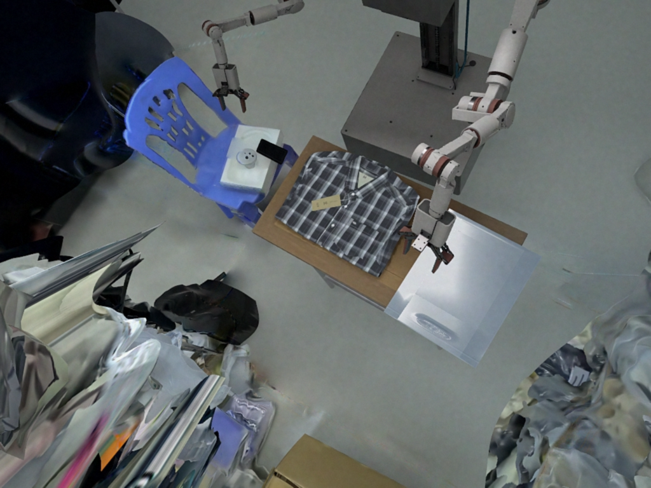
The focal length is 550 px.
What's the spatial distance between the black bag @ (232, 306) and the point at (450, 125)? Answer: Roughly 4.0 feet.
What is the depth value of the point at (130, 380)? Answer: Roughly 4.3 feet.
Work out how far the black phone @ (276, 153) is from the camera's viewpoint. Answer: Roughly 7.6 feet.
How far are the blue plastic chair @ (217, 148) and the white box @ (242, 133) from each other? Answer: Roughly 0.5 feet.
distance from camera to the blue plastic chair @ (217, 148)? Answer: Roughly 8.2 feet.
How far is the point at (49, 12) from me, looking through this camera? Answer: Roughly 7.3 feet.
